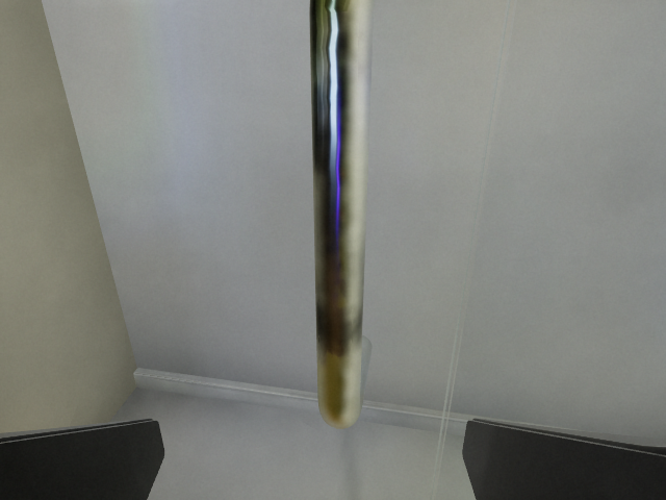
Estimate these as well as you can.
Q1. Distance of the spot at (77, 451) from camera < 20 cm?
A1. Yes.

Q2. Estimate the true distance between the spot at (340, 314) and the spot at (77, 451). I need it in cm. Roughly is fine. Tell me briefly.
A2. Around 11 cm, point to point.

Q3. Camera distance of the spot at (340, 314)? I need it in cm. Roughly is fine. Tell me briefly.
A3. 17 cm.

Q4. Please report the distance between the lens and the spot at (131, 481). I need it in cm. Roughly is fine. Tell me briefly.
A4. I'd say 9 cm.

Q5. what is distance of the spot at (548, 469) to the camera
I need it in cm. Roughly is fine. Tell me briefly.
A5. Approximately 7 cm.

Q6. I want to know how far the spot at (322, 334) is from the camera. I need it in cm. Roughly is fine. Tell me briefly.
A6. About 18 cm.

